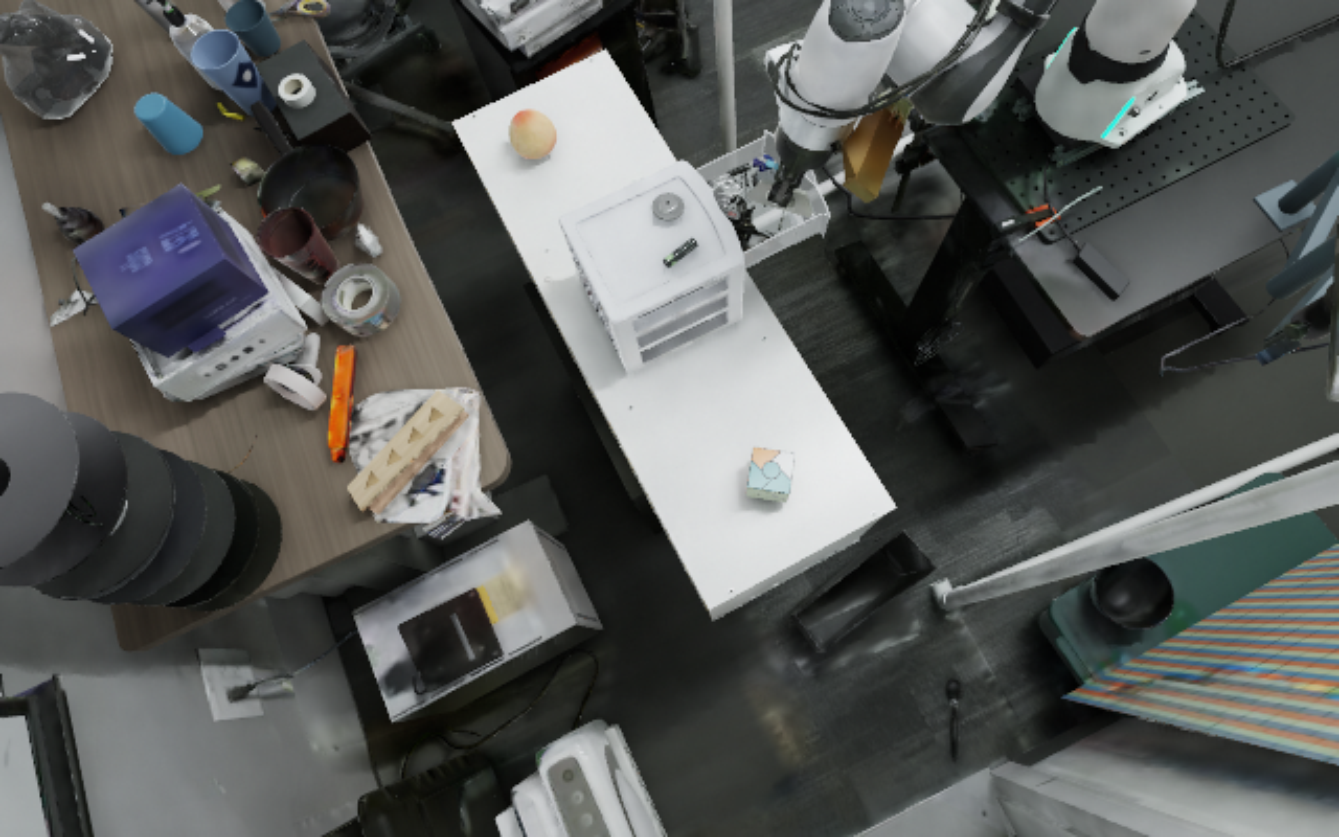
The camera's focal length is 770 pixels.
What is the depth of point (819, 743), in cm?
170.1
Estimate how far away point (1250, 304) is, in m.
1.93
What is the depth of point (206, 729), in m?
1.27
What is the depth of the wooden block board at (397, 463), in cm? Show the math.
Physical size ≈ 20.8 cm
Endpoints: (358, 506), (454, 402)
Size in pixels = sqrt((454 - 358)^2 + (506 - 402)^2) = 142 px
Distance = focal length * physical size / size in pixels = 770 * 20.8 / 142 = 112.8 cm
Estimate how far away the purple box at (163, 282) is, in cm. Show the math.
Physical size ≈ 20.7 cm
Endpoints: (107, 318), (236, 238)
Size in pixels = sqrt((236 - 107)^2 + (318 - 238)^2) = 152 px
Distance = focal length * physical size / size in pixels = 770 * 20.7 / 152 = 104.9 cm
